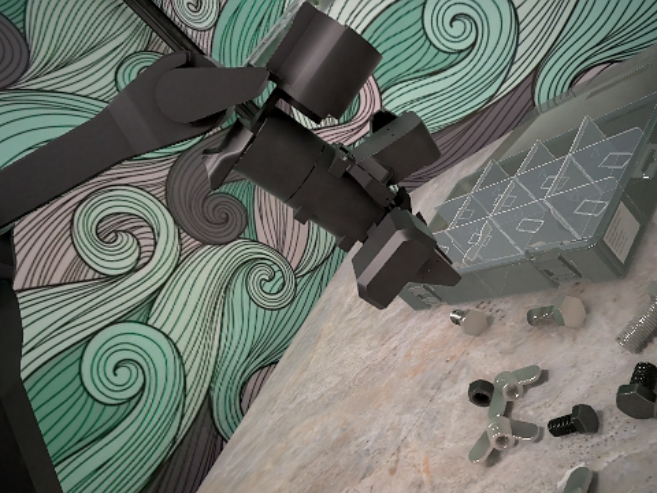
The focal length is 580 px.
Q1. What's the distance to the surface at <414, 329> from the camera position? (in centimeters) Tell me briefly.
A1. 67.6 cm, roughly.

Q2. What's the distance to the silver fastener at pixel <505, 381> from the camera position? (in centimeters) Tell me briefly.
A2. 44.6 cm, roughly.

Q3. What's the distance to the surface at <616, 366> from the camera position? (in centimeters) Tell me briefly.
A3. 39.6 cm, roughly.

Q4. What's the distance to the grey clear compartment box at pixel <612, 143> from the camera position? (in centimeters) Tell me briefly.
A4. 51.3 cm, roughly.

Q5. What's the distance to the surface at <97, 432> from the camera position? (in centimeters) Tell me briefly.
A5. 84.3 cm, roughly.

Q6. What's the distance to the surface at <507, 51> from the camera position? (in centimeters) Tell me briefly.
A6. 87.7 cm, roughly.

Q7. What is the direct line distance between the grey clear compartment box at pixel <612, 143> and the silver fastener at pixel <505, 381>? (in centimeters) Tell me briefly.
A7. They're about 23.9 cm apart.

